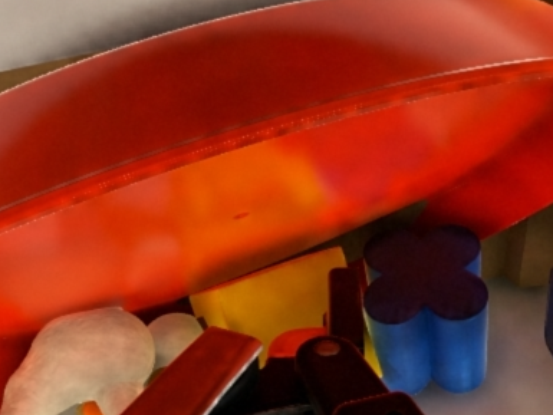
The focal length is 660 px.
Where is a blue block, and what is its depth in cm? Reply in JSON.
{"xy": [448, 332], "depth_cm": 19.0}
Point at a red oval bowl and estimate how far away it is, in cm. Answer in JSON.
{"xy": [282, 106], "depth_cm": 6.4}
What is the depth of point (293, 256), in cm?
22.1
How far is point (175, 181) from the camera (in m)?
0.117
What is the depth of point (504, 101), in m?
0.146
